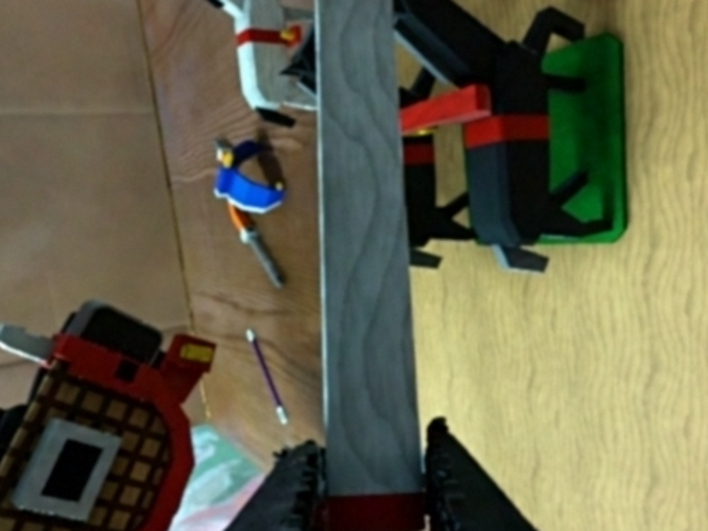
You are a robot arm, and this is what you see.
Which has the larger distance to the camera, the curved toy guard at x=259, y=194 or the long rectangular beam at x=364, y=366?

In terms of distance to the camera, between the curved toy guard at x=259, y=194 and the long rectangular beam at x=364, y=366 the larger belongs to the curved toy guard.

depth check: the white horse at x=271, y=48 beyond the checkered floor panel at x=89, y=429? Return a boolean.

true

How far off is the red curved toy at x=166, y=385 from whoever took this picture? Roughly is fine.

From where the picture was taken, the red curved toy at x=166, y=385 is about 8 inches away.

